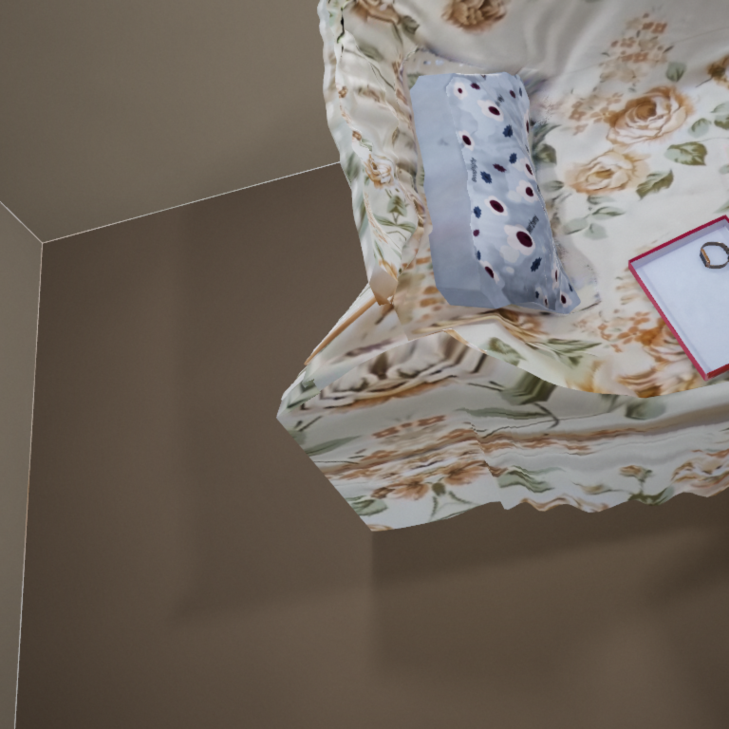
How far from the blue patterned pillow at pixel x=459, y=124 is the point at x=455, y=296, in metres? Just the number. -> 0.36
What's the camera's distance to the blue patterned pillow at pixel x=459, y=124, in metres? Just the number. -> 1.91
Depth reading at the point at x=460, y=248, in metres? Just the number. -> 1.82
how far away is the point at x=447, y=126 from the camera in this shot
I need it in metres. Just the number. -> 1.91
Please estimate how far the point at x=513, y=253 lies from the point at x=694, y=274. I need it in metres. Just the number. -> 0.39
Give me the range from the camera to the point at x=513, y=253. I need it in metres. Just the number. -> 1.85
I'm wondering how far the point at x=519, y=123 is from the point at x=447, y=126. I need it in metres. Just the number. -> 0.20
